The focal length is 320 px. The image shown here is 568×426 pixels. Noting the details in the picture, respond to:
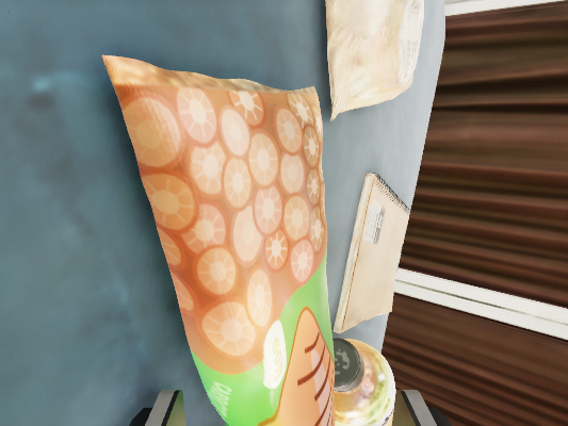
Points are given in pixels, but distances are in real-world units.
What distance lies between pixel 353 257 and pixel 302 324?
183mm

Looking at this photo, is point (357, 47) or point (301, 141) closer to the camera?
point (301, 141)

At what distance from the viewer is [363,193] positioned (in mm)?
302

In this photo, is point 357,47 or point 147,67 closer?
point 147,67

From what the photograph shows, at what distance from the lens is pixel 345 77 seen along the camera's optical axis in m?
0.196

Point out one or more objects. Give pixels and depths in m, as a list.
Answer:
- beige snack bag (382,30): 0.193 m
- brown spiral notebook (370,251): 0.333 m

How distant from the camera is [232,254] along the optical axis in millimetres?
96

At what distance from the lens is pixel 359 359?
207mm

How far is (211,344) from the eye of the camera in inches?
3.97

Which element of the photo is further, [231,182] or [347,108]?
[347,108]

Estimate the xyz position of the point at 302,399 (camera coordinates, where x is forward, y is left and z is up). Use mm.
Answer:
(119, -7, -69)

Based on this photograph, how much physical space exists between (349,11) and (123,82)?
0.142m

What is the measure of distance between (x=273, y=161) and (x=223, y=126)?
0.023m

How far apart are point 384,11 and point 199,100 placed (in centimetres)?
14.9

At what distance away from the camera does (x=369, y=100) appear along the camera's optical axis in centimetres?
24.9

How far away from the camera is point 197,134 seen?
86 mm

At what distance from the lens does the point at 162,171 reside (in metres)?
0.086

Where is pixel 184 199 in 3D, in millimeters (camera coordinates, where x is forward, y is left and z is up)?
(88, 27, 4)
